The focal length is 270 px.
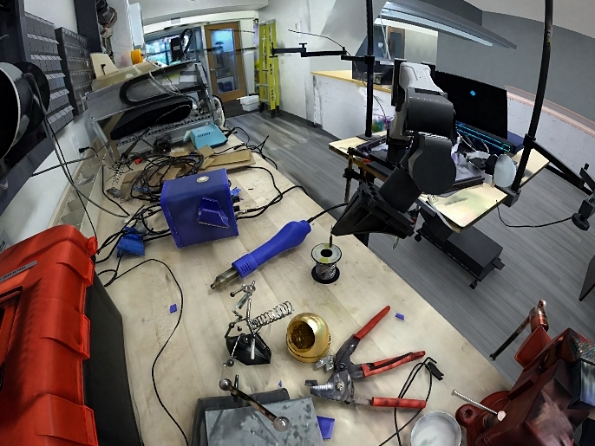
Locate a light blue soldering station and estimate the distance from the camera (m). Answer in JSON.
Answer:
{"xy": [209, 132], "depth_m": 1.044}

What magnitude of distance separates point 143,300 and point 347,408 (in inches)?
16.72

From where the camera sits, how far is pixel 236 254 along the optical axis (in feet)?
1.889

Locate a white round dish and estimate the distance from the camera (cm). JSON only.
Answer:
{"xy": [428, 442], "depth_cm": 25.4}

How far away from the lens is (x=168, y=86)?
113.1 centimetres

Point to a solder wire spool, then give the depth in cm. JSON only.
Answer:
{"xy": [327, 255], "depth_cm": 50.6}

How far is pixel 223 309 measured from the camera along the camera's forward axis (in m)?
0.460

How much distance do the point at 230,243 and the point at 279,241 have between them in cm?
13.3

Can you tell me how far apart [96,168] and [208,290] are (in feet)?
2.857

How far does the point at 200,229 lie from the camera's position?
0.576 m

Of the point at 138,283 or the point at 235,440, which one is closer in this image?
the point at 235,440

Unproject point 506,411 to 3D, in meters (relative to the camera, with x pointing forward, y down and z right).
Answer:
(0.221, 0.247, 0.279)

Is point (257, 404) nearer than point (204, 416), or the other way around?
point (257, 404)

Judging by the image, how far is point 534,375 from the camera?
22.1cm

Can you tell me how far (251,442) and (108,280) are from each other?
478 millimetres

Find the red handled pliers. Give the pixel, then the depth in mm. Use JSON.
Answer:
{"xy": [349, 349], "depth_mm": 381}

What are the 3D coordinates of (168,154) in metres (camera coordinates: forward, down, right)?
(1.095, -0.308, -0.573)

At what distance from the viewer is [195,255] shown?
574 mm

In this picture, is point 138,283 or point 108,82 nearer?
point 138,283

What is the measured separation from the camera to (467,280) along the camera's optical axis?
160.5 cm

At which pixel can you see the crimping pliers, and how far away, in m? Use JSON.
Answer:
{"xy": [342, 380], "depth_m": 0.325}

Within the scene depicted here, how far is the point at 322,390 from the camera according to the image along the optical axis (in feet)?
1.028
